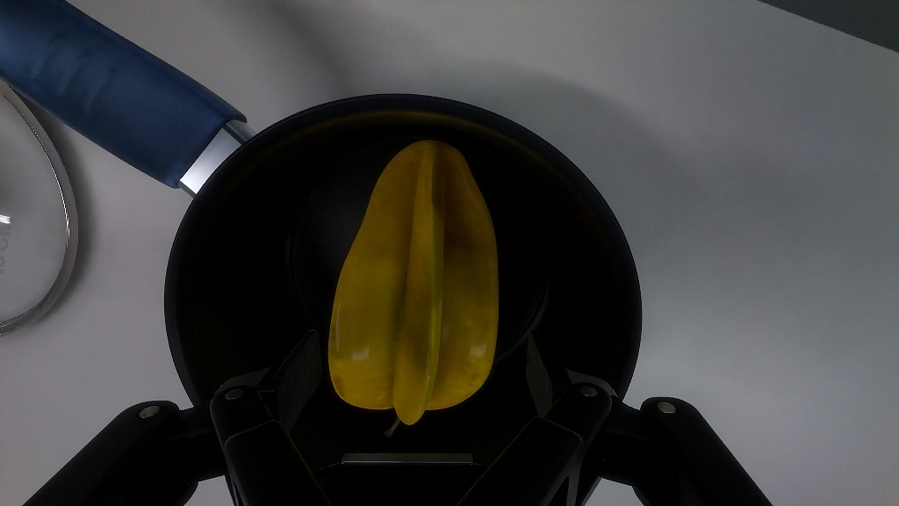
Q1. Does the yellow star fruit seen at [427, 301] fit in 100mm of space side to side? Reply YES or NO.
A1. YES.

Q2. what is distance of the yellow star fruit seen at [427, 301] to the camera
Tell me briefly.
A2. It's about 156mm away.

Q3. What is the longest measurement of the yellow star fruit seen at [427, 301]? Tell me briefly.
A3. Maybe 120mm.

